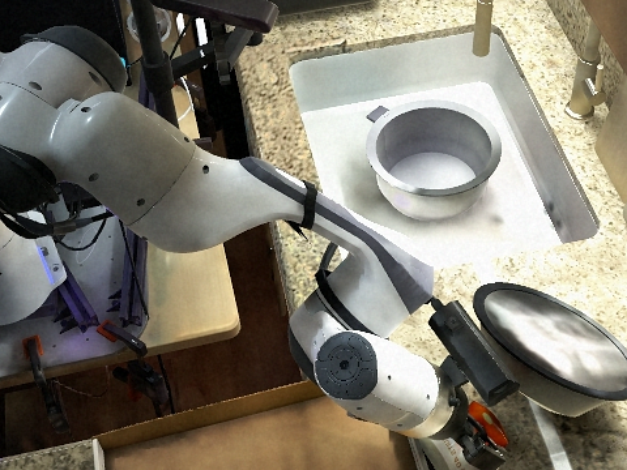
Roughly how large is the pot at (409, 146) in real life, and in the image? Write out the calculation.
Physical span ≈ 22.6 cm
Opposite edges: (368, 160), (500, 160)
Span in pixels = 500 − 368 = 132 px
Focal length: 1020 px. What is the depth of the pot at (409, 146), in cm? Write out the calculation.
Distance = focal length × physical span ÷ span in pixels = 1020 × 22.6 ÷ 132 = 174.6 cm
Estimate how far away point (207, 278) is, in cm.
163.5
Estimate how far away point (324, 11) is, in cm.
194.8
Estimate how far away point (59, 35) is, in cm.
105.7
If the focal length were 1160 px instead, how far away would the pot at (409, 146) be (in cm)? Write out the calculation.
Distance = focal length × physical span ÷ span in pixels = 1160 × 22.6 ÷ 132 = 198.6 cm
